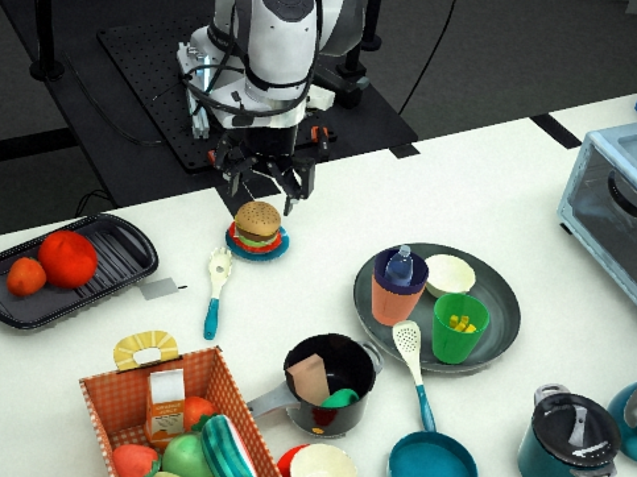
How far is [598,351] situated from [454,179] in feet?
1.370

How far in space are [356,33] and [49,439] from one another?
2.199 feet

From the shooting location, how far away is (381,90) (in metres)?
3.344

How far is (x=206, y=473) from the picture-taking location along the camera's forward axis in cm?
116.1

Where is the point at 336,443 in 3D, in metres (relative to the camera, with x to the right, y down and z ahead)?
(0.024, 0.264, 1.279)

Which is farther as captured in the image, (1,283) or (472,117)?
(472,117)

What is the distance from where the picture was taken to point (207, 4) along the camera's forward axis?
2.127m

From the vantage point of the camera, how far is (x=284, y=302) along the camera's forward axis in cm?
145.4

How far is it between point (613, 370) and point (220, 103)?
26.94 inches

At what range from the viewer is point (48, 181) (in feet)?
9.085

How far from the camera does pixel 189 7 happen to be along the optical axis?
82.98 inches

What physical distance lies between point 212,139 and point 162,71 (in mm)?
220

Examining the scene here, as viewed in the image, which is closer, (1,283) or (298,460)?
(298,460)

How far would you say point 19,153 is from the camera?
272.0 centimetres

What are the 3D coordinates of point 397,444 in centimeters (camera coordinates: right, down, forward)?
(10.1, 26.2, 126.0)

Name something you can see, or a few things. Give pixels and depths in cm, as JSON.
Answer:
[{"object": "toy burger", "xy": [260, 228], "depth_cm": 148.0}, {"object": "dark grey pot", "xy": [339, 356], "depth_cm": 132.1}, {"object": "green plastic cup", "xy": [447, 345], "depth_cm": 136.2}, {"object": "toy watermelon slice", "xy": [240, 469], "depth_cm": 112.3}]

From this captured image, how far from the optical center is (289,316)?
4.704 ft

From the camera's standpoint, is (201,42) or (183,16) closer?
(201,42)
